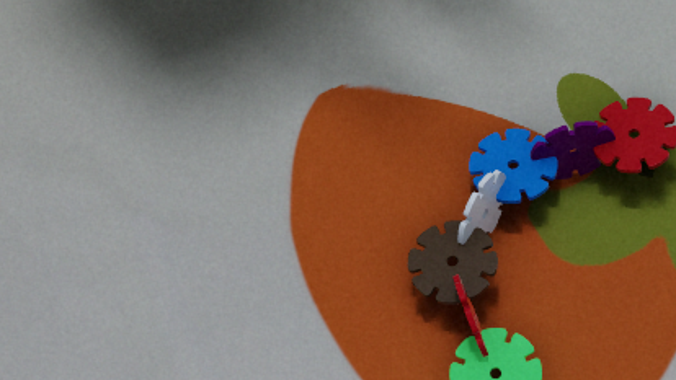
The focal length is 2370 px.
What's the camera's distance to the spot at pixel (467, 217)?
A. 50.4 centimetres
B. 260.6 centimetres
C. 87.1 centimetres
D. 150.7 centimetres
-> C
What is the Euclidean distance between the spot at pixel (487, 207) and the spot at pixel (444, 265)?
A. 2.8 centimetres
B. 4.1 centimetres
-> A
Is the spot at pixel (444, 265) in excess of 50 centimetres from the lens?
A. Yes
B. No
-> A
